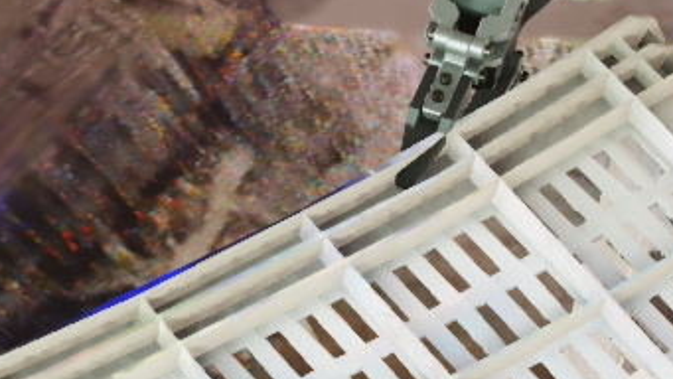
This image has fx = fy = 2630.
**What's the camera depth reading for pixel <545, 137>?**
45.6 in

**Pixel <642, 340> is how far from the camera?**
42.5 in

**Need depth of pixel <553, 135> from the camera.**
45.7 in

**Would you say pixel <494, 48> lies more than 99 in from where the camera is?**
No

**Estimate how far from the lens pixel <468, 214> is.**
44.3 in

